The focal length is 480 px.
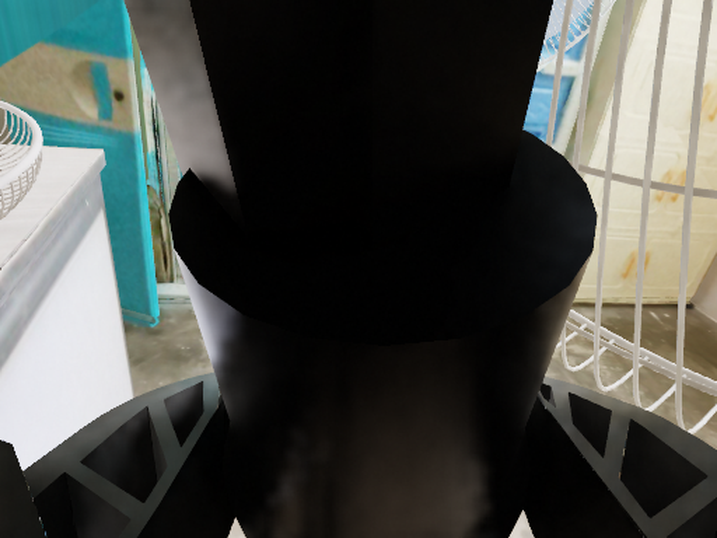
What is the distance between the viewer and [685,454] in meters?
0.067

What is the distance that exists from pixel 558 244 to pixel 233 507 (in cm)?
6.2

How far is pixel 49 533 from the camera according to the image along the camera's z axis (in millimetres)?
61

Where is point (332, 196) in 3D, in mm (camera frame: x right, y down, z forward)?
(-2, -6, 38)

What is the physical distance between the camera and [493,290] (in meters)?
0.038

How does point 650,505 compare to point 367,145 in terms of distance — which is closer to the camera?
point 367,145

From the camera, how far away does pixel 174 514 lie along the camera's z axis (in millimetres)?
61

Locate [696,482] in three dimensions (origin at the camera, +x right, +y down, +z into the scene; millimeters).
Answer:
(45, 29, 64)

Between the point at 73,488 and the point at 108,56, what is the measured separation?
1.090 meters

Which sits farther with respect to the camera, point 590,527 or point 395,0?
point 590,527

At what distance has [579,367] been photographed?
0.159 meters

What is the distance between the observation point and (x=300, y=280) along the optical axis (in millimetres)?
39

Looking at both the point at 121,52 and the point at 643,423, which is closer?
the point at 643,423

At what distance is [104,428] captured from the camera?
0.240ft

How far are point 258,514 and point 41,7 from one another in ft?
3.885

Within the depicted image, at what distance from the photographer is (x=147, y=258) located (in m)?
1.145
